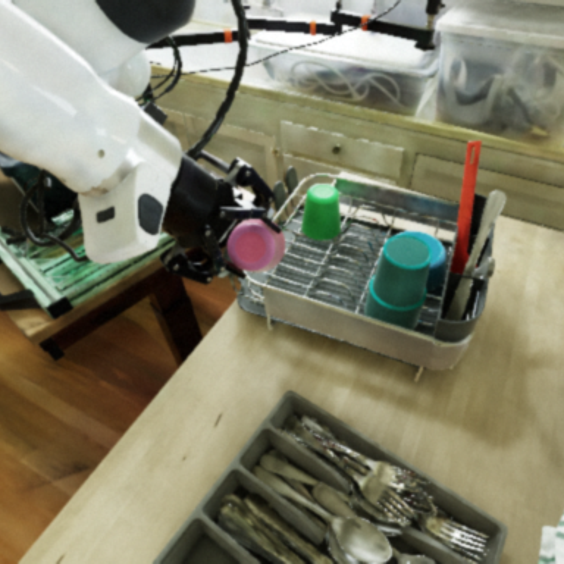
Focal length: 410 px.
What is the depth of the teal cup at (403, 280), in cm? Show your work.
Physical size ≈ 7.1 cm
Opposite edges: (376, 271), (425, 287)
Size in the image = √((425 - 376)² + (287 - 271)²) = 52 px
Depth = focal length · physical size / size in the image = 410 · 7.1 / 52 = 56.0 cm
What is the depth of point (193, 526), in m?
0.469
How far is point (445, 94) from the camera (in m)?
1.164
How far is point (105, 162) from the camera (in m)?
0.305
